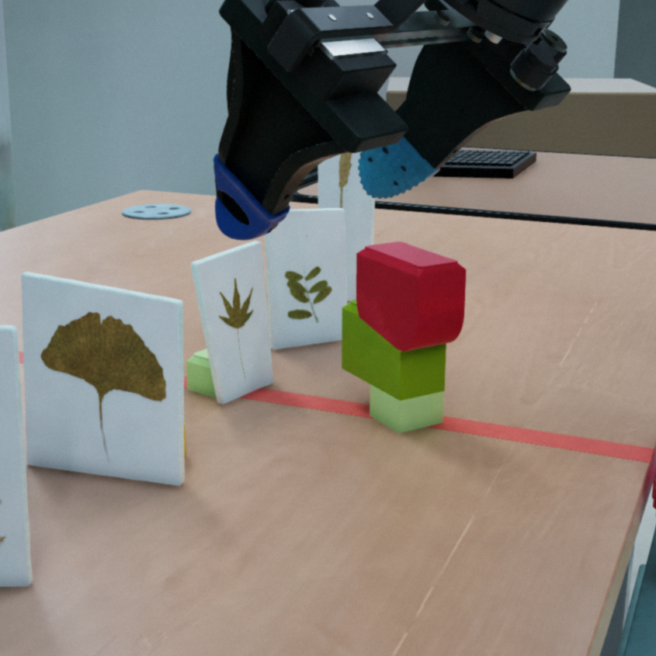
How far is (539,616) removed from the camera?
17.15 inches

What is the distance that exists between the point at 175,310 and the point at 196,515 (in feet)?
0.329

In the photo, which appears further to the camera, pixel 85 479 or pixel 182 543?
pixel 85 479

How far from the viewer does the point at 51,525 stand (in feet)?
1.674

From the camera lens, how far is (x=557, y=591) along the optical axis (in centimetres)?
45.4

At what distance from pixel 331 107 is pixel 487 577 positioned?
0.244 m

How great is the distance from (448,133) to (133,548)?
23.3cm

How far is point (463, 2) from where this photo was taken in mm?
328

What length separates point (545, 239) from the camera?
1105 millimetres

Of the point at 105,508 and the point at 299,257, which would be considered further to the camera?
the point at 299,257

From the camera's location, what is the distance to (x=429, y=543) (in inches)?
19.43

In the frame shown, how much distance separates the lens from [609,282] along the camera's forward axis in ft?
3.081

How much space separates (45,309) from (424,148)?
0.730 feet

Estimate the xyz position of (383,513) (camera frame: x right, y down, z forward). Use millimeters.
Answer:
(27, 91, 522)

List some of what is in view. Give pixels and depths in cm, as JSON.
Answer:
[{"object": "round disc", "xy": [181, 211], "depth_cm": 122.7}, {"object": "black keyboard", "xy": [469, 169], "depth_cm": 150.1}, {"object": "white leaf card", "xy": [213, 370], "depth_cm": 65.3}]

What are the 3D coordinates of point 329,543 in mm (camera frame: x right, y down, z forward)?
(1, 99, 494)

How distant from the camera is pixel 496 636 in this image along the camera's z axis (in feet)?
1.386
